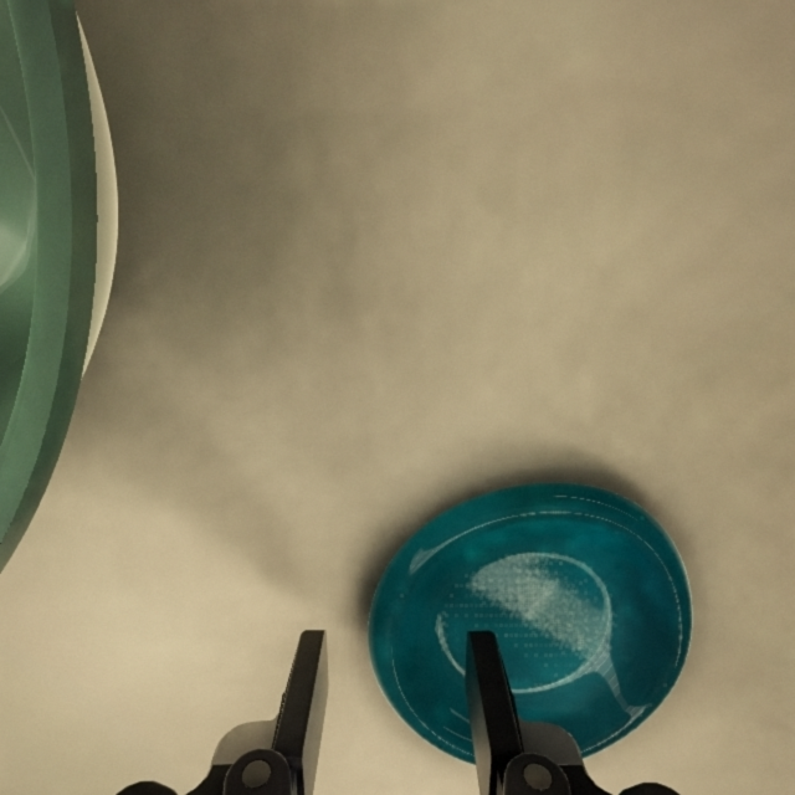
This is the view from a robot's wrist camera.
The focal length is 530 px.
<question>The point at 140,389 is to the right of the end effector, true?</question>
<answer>No</answer>
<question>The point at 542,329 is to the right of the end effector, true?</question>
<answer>Yes</answer>
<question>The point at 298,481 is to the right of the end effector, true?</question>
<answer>No</answer>
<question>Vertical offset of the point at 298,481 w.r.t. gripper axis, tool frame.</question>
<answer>Up 43 millimeters</answer>
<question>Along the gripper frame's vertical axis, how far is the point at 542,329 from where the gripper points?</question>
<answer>Up 86 millimeters</answer>
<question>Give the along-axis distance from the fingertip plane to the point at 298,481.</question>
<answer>About 19 millimeters</answer>
